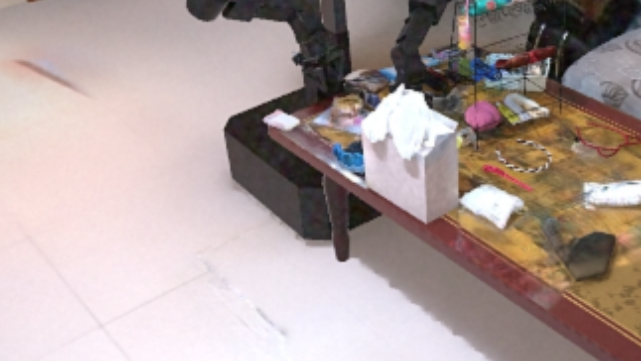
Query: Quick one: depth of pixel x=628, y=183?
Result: 2.39 m
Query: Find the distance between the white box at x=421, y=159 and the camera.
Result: 2.26 m
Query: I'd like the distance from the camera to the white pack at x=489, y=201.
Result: 2.36 m
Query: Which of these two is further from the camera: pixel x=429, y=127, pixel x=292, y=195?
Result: pixel x=292, y=195
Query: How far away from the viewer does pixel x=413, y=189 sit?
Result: 2.34 m
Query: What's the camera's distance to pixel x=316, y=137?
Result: 2.74 m
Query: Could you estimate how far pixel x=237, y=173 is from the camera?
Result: 3.38 m
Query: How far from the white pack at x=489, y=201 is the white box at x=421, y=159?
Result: 0.23 m
